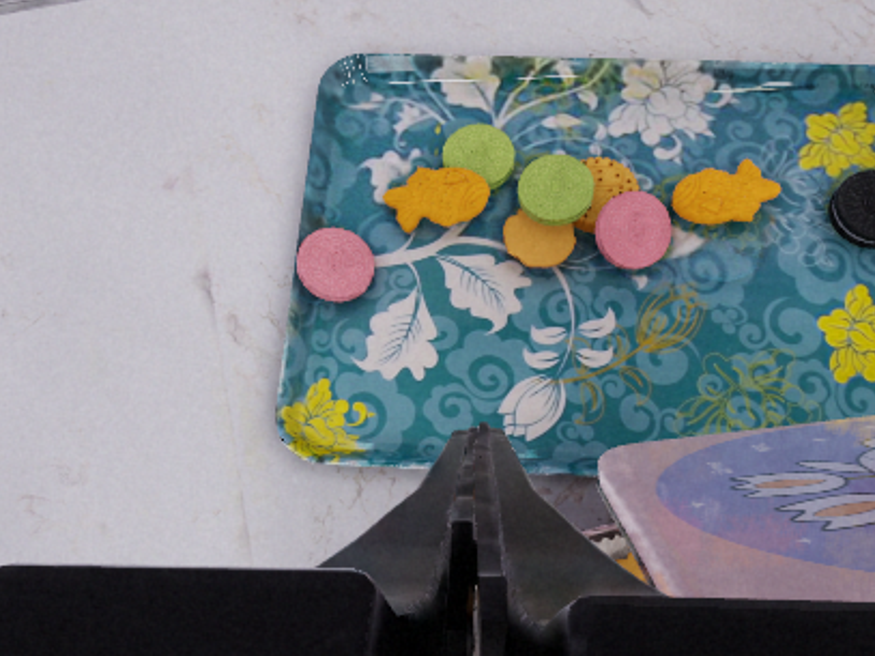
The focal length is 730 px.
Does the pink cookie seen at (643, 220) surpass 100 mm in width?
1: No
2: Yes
1
